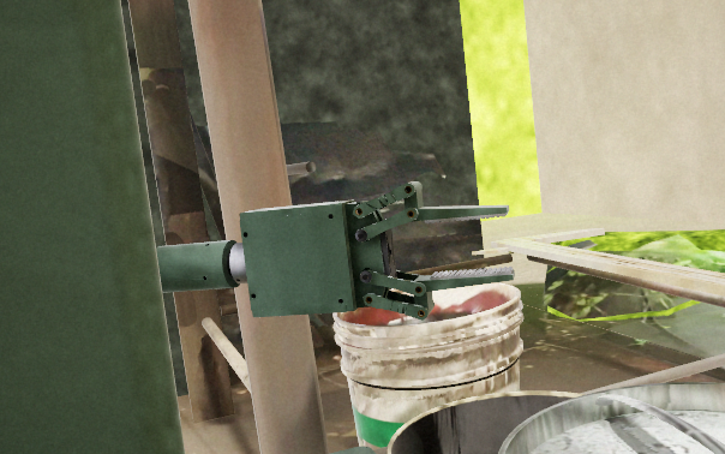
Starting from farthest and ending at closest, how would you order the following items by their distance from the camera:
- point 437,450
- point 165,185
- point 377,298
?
1. point 165,185
2. point 437,450
3. point 377,298

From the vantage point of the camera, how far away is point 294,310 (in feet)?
1.97

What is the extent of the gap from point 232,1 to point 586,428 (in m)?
0.57

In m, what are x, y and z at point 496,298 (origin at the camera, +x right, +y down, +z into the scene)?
(0.225, 0.120, 1.154)

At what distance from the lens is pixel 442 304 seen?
1224 mm

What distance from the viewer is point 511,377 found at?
1.02 m

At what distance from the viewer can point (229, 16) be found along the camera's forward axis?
777 mm

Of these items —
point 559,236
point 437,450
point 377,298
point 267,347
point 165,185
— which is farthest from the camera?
point 165,185

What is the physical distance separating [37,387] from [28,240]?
5.0cm

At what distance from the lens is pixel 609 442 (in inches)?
20.04

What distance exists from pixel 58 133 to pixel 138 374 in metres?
0.09

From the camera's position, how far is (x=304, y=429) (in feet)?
2.71

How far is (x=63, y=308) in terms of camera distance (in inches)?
9.55

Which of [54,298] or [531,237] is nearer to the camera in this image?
[54,298]

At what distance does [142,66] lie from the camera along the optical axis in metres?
1.66

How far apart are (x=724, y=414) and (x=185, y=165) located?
4.587 feet

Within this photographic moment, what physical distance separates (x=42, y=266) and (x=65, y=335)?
0.03m

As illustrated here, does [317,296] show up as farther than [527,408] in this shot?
No

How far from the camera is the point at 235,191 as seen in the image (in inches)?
31.13

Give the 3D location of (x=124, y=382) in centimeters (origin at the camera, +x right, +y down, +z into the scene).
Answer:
(-8.4, 5.5, 25.0)

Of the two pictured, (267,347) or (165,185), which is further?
(165,185)

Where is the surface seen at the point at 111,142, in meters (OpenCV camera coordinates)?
(-0.087, -0.029, 0.246)

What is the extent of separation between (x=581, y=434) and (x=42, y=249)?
0.43 m
